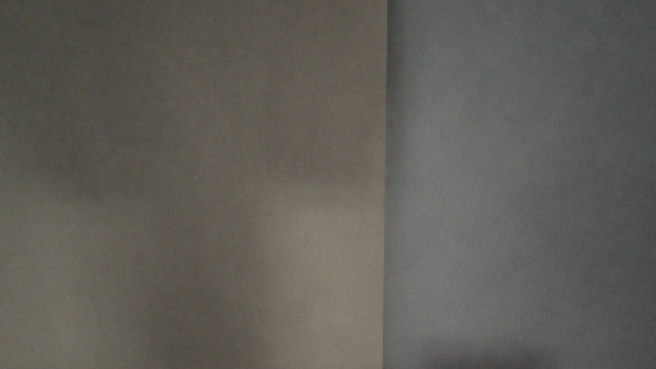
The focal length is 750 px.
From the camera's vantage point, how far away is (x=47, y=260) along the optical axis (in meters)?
0.109

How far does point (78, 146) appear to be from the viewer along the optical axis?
0.101 m

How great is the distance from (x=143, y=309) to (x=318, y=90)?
43 mm

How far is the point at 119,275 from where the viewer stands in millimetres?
110

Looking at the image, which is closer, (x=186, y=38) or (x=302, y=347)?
(x=186, y=38)

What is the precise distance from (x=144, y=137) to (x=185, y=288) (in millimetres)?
24

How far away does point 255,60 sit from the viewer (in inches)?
3.80

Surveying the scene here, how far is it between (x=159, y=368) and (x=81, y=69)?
4.8 cm

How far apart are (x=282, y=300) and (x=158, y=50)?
4.1 centimetres

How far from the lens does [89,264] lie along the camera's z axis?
109 mm

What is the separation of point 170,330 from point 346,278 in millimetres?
28

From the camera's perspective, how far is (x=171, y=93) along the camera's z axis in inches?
3.87

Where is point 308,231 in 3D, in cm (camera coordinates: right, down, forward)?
(-0.3, 0.7, 10.7)

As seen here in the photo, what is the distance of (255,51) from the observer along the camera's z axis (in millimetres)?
96

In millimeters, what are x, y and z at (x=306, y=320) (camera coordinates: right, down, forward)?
(-3, 21, 114)

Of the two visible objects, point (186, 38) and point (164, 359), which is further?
point (164, 359)

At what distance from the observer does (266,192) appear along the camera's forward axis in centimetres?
10.5

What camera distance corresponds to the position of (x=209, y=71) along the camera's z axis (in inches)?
3.82

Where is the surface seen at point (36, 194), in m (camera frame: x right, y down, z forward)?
(-0.040, 0.001, 0.104)
